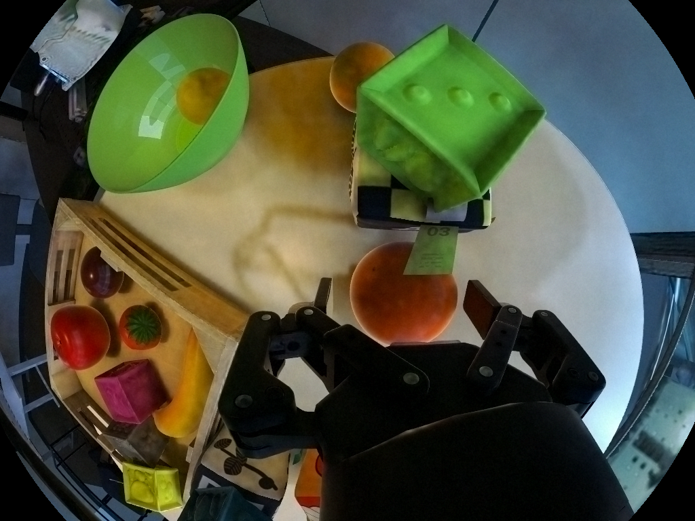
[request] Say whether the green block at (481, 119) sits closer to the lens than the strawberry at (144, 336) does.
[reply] Yes
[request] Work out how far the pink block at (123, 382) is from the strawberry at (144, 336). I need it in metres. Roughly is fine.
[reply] Around 0.06 m
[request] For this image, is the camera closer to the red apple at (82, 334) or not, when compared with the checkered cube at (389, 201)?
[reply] No
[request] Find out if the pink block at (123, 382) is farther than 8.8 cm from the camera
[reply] Yes
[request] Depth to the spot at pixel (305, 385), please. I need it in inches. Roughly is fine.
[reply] Around 9 in
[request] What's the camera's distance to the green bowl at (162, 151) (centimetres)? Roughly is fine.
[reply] Around 20 cm
